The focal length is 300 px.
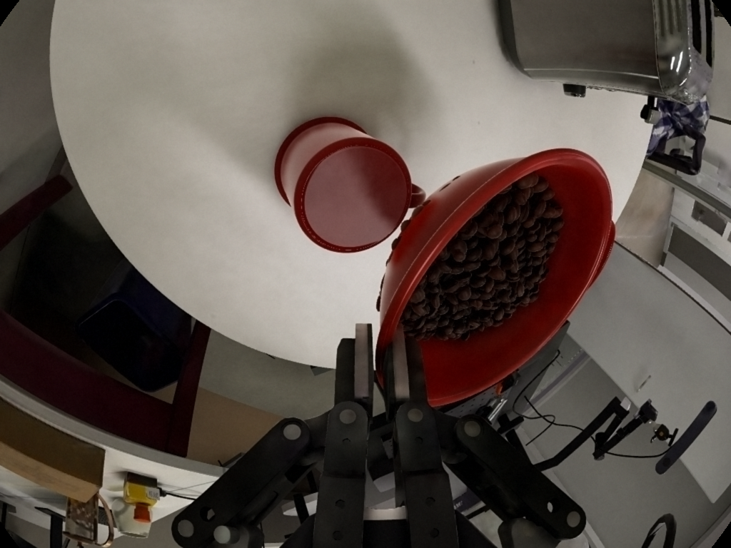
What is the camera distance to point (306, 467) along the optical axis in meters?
0.092

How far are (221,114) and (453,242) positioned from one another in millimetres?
195

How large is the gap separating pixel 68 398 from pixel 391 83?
721 millimetres

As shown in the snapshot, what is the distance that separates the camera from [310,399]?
168.9 cm

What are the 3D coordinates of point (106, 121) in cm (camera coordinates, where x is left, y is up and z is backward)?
(20.2, 11.9, -15.5)

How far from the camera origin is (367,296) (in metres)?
0.350

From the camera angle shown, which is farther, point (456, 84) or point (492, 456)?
point (456, 84)

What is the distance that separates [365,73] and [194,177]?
163 millimetres

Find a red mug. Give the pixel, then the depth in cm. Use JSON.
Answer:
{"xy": [329, 185], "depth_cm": 17.6}

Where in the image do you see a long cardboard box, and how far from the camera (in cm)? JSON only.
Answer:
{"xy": [79, 463], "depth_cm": 28.3}

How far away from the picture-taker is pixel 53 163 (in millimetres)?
525

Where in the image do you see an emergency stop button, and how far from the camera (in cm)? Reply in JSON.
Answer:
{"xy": [143, 487], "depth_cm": 40.4}

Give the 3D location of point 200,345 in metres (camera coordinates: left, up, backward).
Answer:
(0.469, -0.205, -0.765)

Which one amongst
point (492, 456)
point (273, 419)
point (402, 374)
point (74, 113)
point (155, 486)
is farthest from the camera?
point (273, 419)

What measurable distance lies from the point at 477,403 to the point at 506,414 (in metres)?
0.312

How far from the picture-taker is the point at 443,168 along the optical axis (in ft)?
0.951

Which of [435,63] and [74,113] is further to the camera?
[435,63]

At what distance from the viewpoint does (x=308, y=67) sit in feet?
0.644

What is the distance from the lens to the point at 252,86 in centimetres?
19.0

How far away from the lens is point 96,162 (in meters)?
0.167
